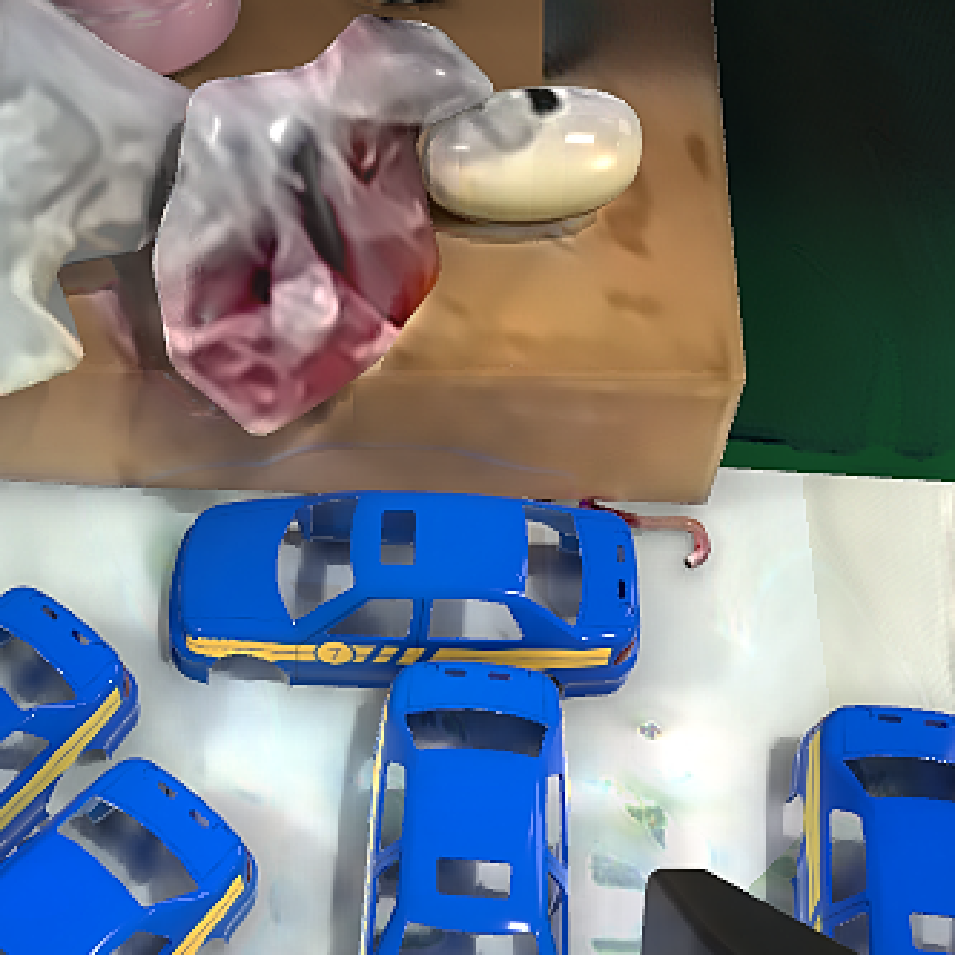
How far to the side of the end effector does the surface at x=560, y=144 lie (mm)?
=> 89 mm right.
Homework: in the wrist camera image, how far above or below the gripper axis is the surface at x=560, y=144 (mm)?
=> 48 mm up.
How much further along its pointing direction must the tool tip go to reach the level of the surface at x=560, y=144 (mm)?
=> 338 mm.
